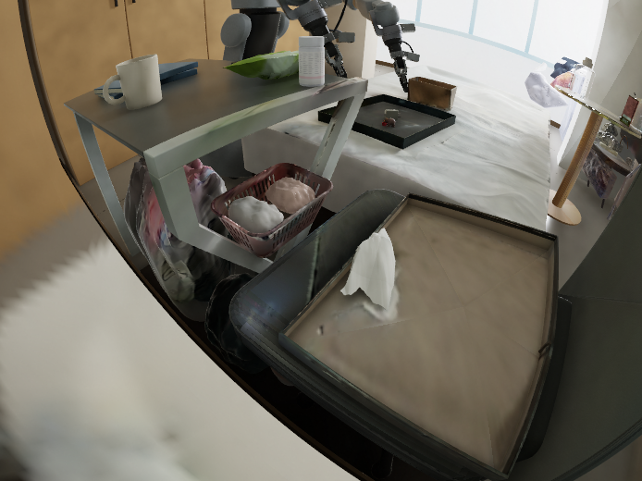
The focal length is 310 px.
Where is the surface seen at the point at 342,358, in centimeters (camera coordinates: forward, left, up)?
(36.3, -2.8, -14.8)

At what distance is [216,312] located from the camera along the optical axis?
23.78 inches

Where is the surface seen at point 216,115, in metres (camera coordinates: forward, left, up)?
(0.389, 0.147, 0.178)

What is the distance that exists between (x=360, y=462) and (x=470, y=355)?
0.441 meters

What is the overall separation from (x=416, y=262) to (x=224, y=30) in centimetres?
111.1

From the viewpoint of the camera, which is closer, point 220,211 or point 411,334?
point 411,334

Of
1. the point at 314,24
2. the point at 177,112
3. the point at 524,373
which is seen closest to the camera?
the point at 524,373

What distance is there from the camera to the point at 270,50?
110.5 centimetres

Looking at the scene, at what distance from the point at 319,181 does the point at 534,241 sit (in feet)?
1.404

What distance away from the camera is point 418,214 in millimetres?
601

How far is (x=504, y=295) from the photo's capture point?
0.406 m

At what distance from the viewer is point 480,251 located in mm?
491

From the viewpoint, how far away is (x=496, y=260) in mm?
468

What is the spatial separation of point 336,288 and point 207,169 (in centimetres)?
33.3

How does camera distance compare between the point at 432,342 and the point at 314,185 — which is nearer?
the point at 432,342

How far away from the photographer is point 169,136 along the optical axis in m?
0.337

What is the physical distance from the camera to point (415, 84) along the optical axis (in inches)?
43.97
